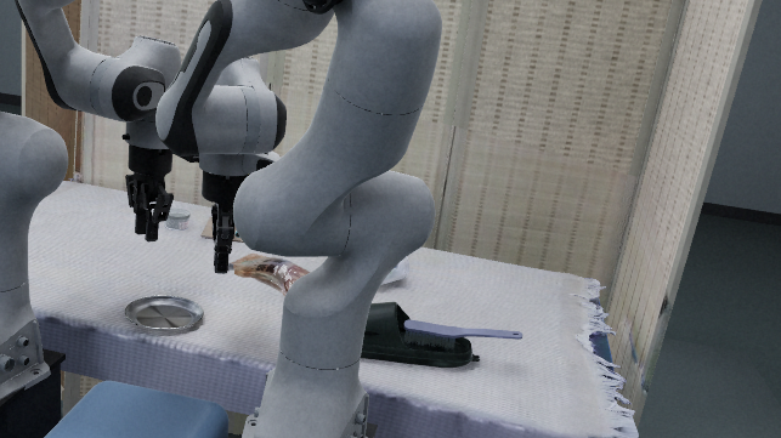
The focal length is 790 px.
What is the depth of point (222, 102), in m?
1.07
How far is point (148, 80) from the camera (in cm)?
122.5
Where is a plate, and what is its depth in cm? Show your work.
Location: (168, 309)
Opposite edges: (125, 313), (203, 313)
Apparent size = 203 − 125 = 78 px
Physical size ≈ 13.6 cm
Distance = focal length × physical size ÷ apparent size = 790 × 13.6 ÷ 78 = 137.7 cm
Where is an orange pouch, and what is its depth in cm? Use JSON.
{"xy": [269, 267], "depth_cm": 128.2}
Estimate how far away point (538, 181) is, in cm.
202.9
